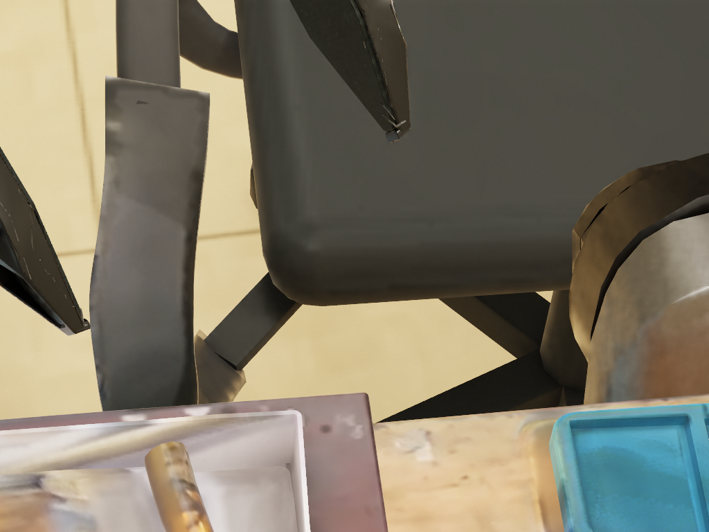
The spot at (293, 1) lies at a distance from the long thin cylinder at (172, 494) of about 16cm.
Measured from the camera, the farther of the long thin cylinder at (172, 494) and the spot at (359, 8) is the long thin cylinder at (172, 494).
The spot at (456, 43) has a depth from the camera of 136cm.
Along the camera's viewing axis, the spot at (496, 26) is 137cm out.
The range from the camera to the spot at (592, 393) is 96cm.
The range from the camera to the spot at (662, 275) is 94cm.
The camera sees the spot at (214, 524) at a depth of 66cm.
